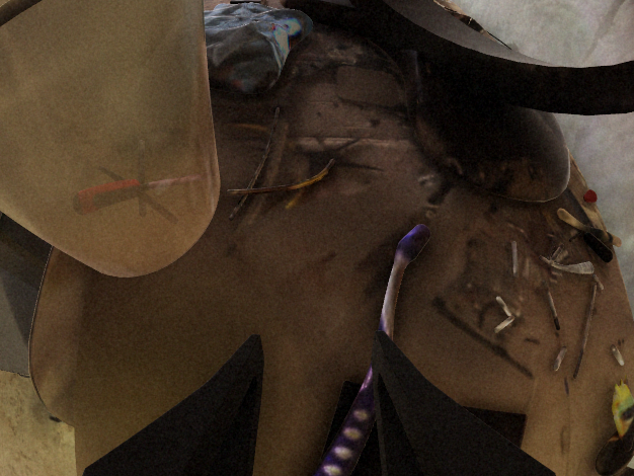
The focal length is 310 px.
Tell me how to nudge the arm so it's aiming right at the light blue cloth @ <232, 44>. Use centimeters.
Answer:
7.6 cm to the left and 12.6 cm up
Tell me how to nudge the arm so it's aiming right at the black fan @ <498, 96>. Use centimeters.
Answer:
14.9 cm to the right and 8.8 cm up
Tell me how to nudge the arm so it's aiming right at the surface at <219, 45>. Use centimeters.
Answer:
9.0 cm to the left and 12.8 cm up
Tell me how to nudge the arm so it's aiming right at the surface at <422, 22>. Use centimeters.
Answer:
10.3 cm to the right and 15.8 cm up
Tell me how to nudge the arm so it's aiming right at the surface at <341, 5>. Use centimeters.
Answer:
2.6 cm to the right and 19.0 cm up
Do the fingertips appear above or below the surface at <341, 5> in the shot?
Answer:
Below
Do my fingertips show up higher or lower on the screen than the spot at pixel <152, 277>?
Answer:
Lower
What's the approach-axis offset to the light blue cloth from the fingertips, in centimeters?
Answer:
Roughly 20.1 cm
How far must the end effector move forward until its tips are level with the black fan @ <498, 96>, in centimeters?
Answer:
Roughly 16.5 cm
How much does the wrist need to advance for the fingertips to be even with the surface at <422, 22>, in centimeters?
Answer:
Roughly 24.6 cm
